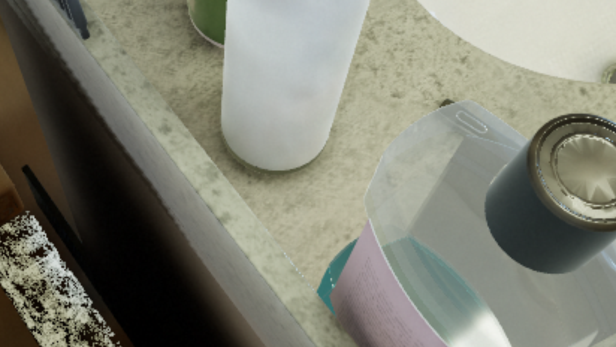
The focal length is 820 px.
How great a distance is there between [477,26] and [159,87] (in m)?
0.354

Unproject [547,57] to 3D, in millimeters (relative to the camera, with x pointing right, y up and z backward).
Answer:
(226, 110, -785)

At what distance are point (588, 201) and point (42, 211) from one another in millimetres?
1297

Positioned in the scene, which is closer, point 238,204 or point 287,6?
point 287,6

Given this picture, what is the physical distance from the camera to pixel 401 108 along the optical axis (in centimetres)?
57.3

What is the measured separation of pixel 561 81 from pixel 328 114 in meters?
0.206

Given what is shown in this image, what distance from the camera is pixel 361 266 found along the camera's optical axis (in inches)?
15.11

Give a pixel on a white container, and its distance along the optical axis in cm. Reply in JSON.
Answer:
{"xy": [313, 27], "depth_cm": 38.8}

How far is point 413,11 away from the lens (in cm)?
61.1

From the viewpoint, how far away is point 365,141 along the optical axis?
21.98 inches

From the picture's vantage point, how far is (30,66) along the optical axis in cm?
67.2

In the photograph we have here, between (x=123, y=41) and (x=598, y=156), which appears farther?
(x=123, y=41)

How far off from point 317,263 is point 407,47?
0.593 ft

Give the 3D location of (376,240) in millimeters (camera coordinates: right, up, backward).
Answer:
(29, -28, -352)

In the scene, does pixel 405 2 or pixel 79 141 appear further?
pixel 79 141

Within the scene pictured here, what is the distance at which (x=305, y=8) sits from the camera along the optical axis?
374mm

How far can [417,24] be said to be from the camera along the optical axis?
0.606 meters

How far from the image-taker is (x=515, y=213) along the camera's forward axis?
0.895 feet
